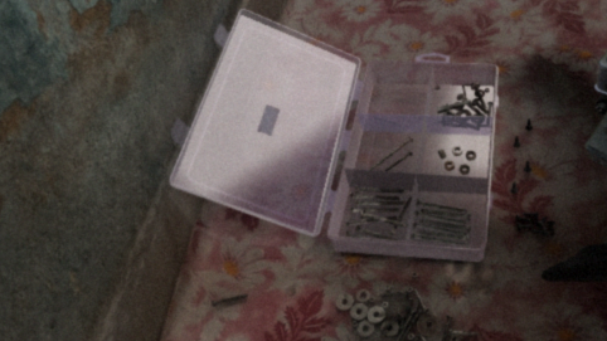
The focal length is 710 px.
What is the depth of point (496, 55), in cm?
87.9
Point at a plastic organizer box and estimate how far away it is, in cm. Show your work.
Location: (302, 92)
Opposite edges: (197, 109), (490, 174)
Apparent span = √((490 - 197)² + (174 - 109)²) = 300 px
Actual span ≈ 31.7 cm
Distance = focal length × actual span / apparent span = 710 × 31.7 / 300 = 75.0 cm
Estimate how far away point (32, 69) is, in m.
0.49
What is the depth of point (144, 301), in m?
0.64
